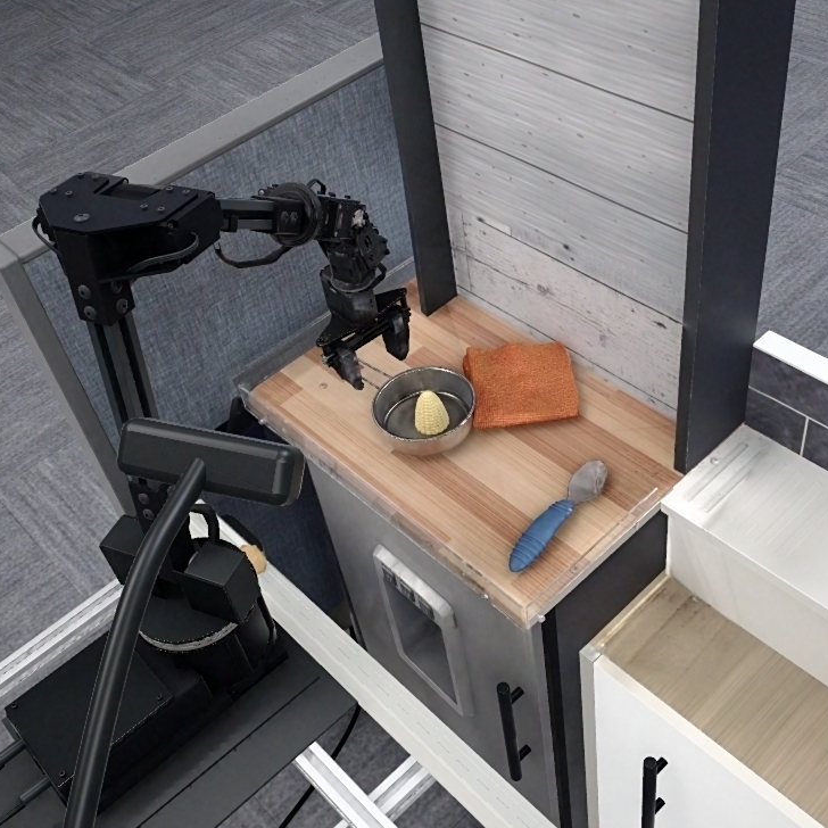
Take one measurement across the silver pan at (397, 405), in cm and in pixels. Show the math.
True size ≈ 9.5 cm
Edges: (371, 405), (471, 415)
Size in pixels = sqrt((471 - 371)^2 + (415 - 405)^2) = 100 px
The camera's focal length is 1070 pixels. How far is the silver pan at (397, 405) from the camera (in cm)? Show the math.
Depth = focal length * true size / size in pixels = 1070 * 9.5 / 100 = 101.7 cm
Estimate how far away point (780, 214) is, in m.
2.124
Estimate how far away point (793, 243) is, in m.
2.054
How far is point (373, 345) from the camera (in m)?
1.088
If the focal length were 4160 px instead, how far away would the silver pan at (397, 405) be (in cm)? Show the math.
Depth = focal length * true size / size in pixels = 4160 * 9.5 / 100 = 395.2 cm
